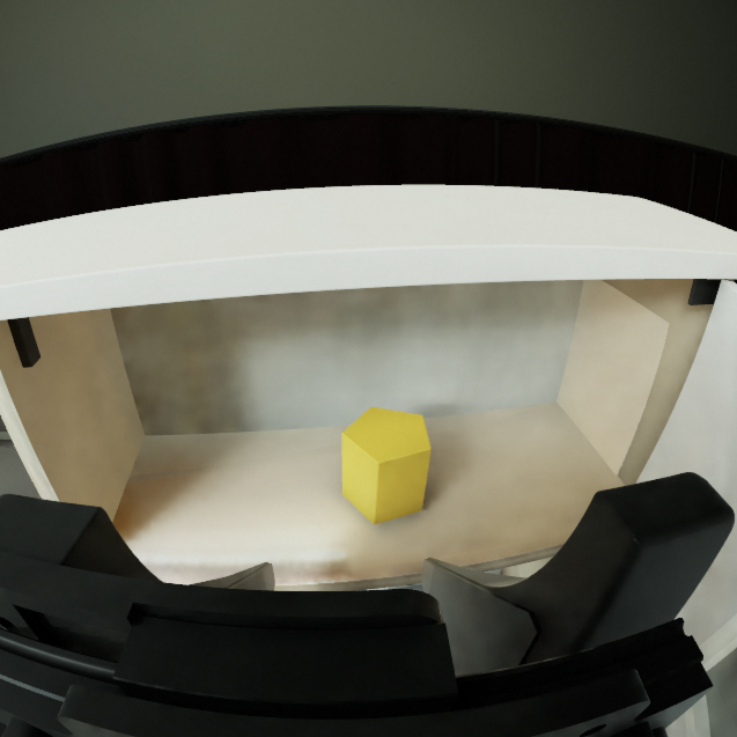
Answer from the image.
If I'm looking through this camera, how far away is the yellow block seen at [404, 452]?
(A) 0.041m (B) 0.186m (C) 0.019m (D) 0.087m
B
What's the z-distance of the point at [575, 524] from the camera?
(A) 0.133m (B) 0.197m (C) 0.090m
B
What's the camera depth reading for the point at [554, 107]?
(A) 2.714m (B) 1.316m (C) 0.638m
B
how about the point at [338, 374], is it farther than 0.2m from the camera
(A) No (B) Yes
B
